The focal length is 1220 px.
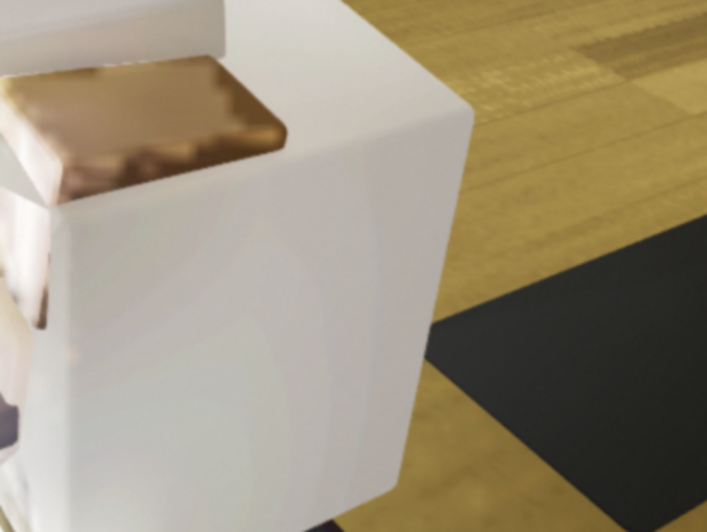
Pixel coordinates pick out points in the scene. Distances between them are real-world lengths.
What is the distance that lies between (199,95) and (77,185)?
7.4 cm

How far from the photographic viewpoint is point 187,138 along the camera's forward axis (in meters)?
0.454

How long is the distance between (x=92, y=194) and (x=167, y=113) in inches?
1.88

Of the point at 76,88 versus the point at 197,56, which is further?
the point at 197,56

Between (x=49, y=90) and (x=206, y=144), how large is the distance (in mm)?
63

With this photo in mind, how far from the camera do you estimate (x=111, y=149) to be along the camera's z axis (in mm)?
435

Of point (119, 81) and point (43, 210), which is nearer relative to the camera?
point (43, 210)

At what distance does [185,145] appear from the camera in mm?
452

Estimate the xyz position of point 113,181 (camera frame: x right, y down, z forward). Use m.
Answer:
(-0.087, -0.030, 0.440)

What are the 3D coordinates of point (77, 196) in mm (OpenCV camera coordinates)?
(-99, -25, 434)

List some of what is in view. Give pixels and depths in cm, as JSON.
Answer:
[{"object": "brown rectangular block", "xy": [172, 97], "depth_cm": 47.5}]

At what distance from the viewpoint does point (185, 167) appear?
45.8 cm

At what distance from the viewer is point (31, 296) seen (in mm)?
463

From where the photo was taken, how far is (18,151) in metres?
0.447

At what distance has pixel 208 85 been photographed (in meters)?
0.490

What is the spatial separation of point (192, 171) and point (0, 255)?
0.087 m

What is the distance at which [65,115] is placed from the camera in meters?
0.445

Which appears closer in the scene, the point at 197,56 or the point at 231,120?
the point at 231,120
